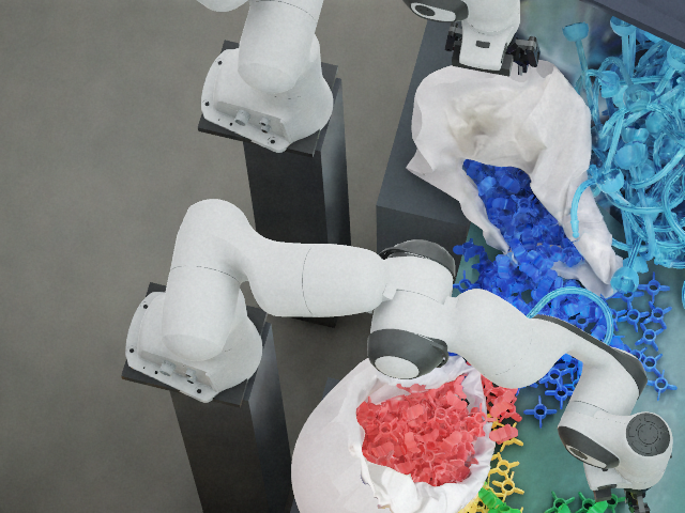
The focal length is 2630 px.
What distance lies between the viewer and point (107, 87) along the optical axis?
5.52 metres

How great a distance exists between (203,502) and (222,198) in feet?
2.35

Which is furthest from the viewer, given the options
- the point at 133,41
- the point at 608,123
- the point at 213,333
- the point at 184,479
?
the point at 133,41

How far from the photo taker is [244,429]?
4478mm

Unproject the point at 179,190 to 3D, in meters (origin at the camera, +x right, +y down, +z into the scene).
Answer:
(-0.338, -0.136, 5.439)

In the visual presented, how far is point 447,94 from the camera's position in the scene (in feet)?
14.74

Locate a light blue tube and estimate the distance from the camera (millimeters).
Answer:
(577,196), 4458 millimeters

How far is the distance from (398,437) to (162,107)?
135.4cm

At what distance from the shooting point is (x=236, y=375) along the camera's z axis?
428.7 cm

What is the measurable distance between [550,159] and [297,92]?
1.502 ft

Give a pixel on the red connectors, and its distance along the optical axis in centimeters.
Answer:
(499, 406), 444.6 centimeters

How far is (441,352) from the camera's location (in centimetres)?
389.9

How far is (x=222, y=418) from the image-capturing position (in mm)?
4453

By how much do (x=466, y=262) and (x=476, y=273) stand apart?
2.7cm

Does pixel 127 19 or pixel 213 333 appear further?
pixel 127 19

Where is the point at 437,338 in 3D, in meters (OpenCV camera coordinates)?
(0.140, 0.121, 3.893)

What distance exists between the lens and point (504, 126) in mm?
4419

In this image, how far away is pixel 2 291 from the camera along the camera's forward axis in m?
5.37
